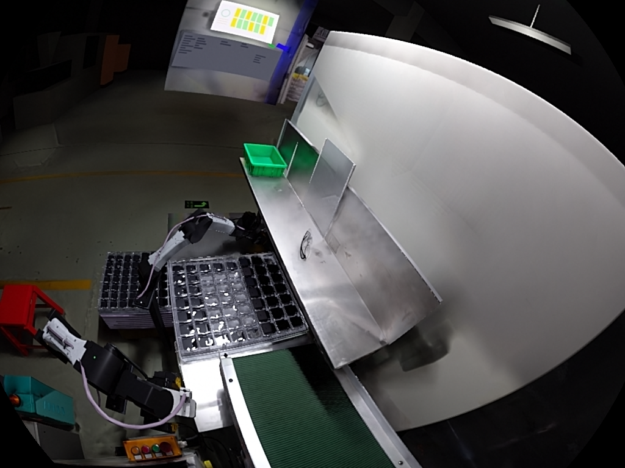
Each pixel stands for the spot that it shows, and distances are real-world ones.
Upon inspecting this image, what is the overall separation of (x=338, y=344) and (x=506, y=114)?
0.707 meters

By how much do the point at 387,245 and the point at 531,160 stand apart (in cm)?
43.3

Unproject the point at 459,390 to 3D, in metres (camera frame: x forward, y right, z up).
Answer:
(0.452, 0.390, -0.416)

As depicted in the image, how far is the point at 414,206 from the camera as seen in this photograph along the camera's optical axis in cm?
60.7

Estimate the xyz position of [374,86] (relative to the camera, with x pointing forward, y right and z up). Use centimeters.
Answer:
(69.5, 21.4, 51.2)

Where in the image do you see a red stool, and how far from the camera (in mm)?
(61, 311), 1013 mm

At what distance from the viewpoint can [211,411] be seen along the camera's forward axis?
62.6cm

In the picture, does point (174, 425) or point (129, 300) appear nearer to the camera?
point (174, 425)

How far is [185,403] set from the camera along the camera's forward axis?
34.8cm

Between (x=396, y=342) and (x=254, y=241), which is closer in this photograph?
(x=396, y=342)

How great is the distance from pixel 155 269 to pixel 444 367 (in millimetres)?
1062

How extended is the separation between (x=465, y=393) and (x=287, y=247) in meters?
0.710

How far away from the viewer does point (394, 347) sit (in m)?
0.653

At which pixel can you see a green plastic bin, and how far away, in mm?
(260,160), 1205 mm

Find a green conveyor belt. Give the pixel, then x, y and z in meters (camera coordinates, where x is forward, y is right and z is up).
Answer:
(333, 432), at (0.503, 0.059, -0.559)

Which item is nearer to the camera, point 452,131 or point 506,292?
point 506,292

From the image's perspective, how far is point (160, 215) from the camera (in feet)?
7.230

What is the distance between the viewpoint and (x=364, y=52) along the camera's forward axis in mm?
713

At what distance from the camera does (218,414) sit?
63.0cm

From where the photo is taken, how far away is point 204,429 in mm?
565
